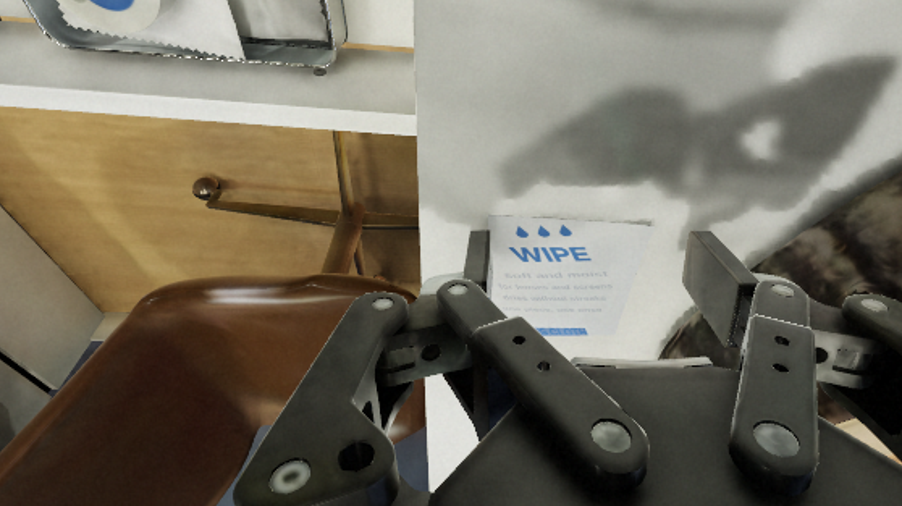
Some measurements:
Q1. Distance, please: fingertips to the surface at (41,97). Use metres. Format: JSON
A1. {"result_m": 0.273}

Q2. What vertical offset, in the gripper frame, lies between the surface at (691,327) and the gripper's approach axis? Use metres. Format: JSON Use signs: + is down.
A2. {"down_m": 0.043}

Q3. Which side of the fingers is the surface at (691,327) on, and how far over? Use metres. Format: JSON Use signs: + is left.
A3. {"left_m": -0.050}

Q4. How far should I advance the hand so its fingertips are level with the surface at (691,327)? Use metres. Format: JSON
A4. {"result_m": 0.011}

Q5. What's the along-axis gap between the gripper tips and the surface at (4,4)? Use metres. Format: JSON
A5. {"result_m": 0.125}

